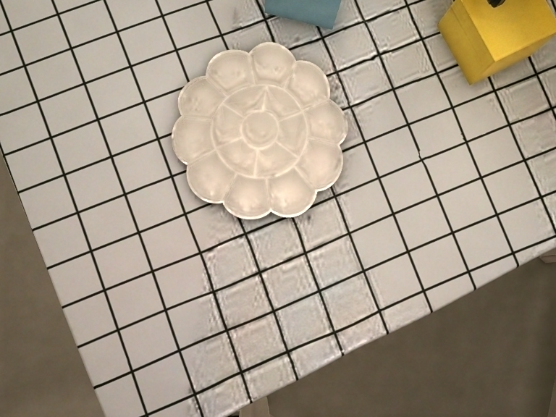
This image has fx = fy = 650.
lens-to-white plastic paint palette @ (249,137) distance: 63.8 cm
viewer distance to point (137,226): 63.3 cm
range to point (205,200): 62.4 cm
depth at point (495,237): 64.6 cm
viewer distance to point (529,255): 64.5 cm
dist the white plastic paint palette @ (249,137) to point (529,255): 30.0 cm
measured distance point (439,36) to point (495,237): 21.2 cm
